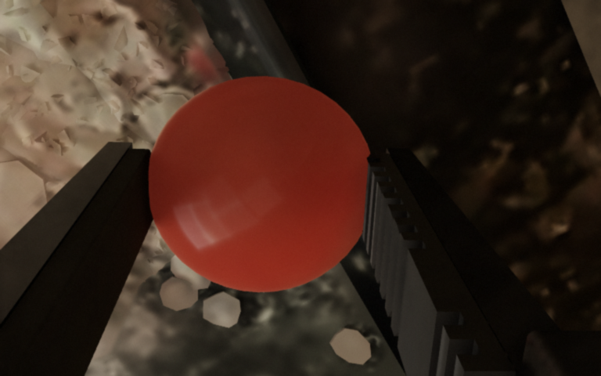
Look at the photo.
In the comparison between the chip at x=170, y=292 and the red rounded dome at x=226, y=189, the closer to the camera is the red rounded dome.
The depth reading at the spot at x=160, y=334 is 21 centimetres.
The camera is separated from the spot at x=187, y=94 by 18 centimetres.
